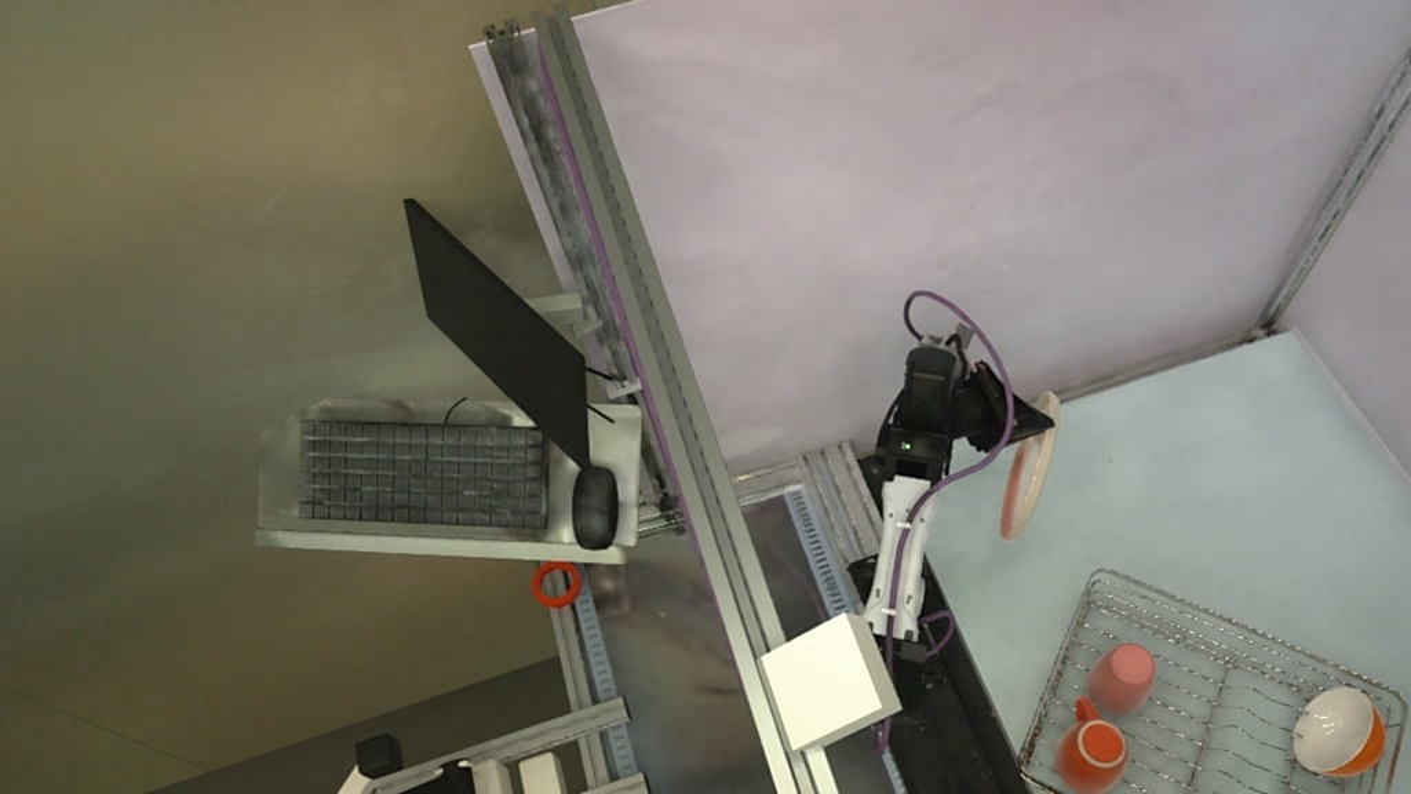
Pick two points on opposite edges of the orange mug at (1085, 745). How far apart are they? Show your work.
Actual span ≈ 8.3 cm
Edge pixels: (1063, 736), (1126, 762)
Apparent span = √((1126 − 1063)² + (762 − 736)²) = 68 px
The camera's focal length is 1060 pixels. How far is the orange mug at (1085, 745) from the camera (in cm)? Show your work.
Depth = focal length × actual span / apparent span = 1060 × 8.3 / 68 = 129.4 cm
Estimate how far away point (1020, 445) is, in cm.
152.9
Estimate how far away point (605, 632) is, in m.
1.598
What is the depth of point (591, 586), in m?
1.638
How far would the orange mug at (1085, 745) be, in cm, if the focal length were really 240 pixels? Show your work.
Depth = focal length × actual span / apparent span = 240 × 8.3 / 68 = 29.3 cm
